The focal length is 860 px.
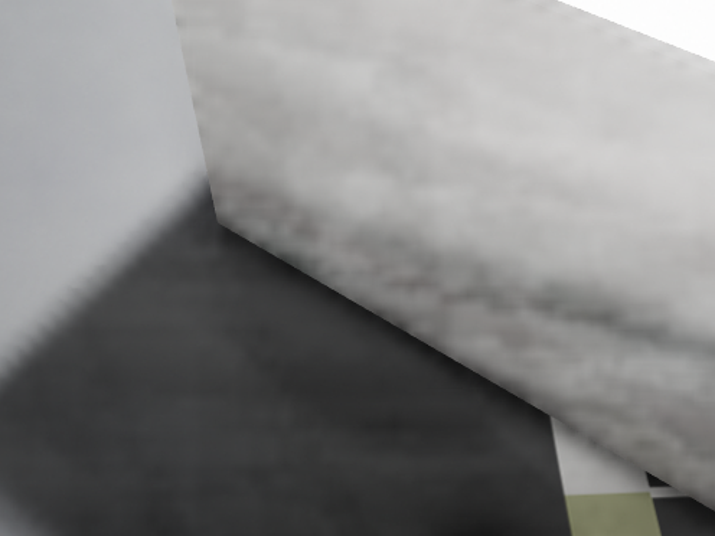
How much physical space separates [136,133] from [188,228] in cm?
2.4

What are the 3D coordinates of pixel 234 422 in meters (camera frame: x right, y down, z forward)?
(-0.017, 0.021, 0.117)

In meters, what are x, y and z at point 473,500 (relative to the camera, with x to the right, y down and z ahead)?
(0.015, 0.030, 0.110)

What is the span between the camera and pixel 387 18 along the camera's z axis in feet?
0.28

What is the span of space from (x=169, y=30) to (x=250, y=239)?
2.19 inches

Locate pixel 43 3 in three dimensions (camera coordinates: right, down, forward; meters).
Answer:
(-0.063, -0.053, 0.171)

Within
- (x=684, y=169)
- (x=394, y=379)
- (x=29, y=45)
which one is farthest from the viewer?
(x=29, y=45)

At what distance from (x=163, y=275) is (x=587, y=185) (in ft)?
0.24

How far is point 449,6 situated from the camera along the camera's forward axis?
0.08 metres

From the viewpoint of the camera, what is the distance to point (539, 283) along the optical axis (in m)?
0.10

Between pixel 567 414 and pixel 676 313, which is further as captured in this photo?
pixel 567 414

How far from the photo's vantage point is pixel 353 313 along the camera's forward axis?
127 mm

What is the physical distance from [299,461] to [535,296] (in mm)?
39

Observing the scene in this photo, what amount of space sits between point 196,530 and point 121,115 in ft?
0.26

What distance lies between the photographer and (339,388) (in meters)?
0.12

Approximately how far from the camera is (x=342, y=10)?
0.09 m

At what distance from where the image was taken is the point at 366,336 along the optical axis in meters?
0.12

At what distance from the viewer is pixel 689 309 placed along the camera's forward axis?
0.09 m

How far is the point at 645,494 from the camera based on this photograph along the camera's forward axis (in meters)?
0.11

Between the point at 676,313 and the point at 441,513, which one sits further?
the point at 441,513

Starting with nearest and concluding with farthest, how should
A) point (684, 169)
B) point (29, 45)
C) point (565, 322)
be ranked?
point (684, 169)
point (565, 322)
point (29, 45)

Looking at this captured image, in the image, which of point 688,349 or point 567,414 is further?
point 567,414
